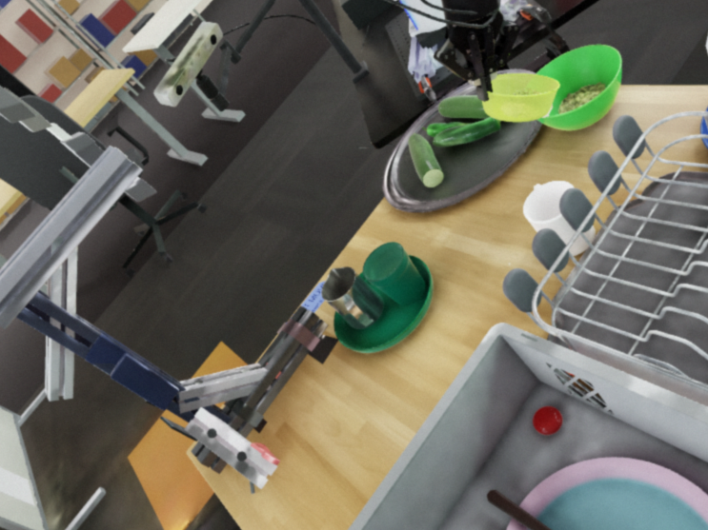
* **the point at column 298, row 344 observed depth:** 1.050 m
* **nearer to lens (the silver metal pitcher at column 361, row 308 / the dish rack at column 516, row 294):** the dish rack
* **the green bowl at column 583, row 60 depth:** 1.023 m
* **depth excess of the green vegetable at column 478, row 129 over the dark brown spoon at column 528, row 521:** 0.478 m
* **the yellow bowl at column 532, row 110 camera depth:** 0.913 m
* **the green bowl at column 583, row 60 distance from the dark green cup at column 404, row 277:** 0.471 m
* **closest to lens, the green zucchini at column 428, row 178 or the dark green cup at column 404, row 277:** the dark green cup
